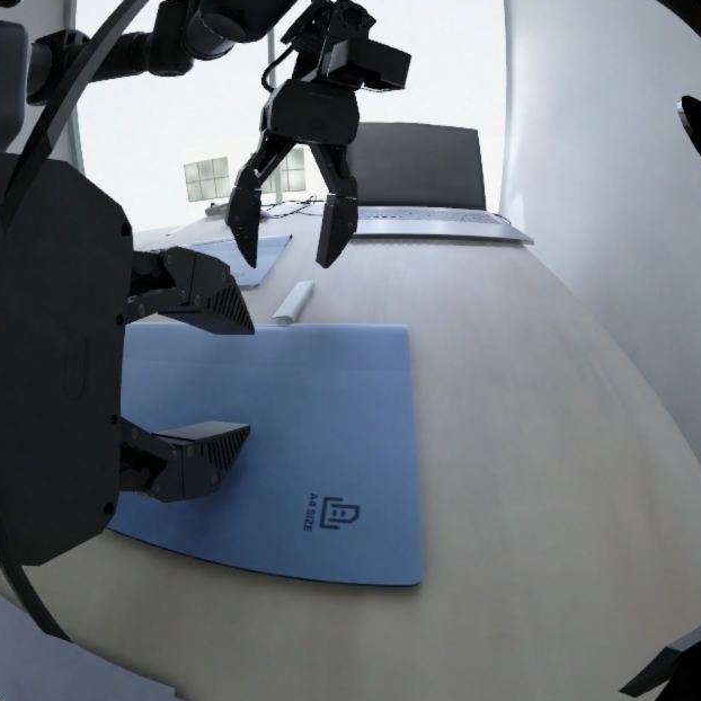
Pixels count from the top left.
**What's the depth to the spot at pixel (96,362)?**
62 millimetres.

**Depth estimate for the spot at pixel (105,379), please.**
65 millimetres.

**I wonder if the spot at pixel (535,334) is further away from the camera than the spot at pixel (210,594).**
Yes.

**What's the 3D distance the spot at pixel (210,594) to the spot at pixel (96,362)?**
128 millimetres.

**How far do you reckon the spot at pixel (258,589) is from the spot at pixel (541,575)?**
136 millimetres.

**Compute the depth of the spot at pixel (541,575) in camera coordinates.**
123 millimetres.

